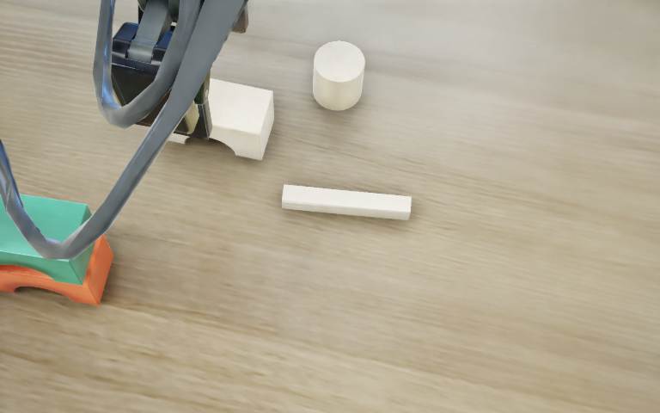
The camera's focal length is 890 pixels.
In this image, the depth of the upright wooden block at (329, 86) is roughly 50.1 cm.
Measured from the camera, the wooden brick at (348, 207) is 48.3 cm away.
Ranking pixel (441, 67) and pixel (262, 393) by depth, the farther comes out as pixel (441, 67).
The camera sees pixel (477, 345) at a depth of 45.9 cm.
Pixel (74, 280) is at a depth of 43.1 cm.
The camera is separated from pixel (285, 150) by 50.9 cm.
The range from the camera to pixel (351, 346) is 45.6 cm.
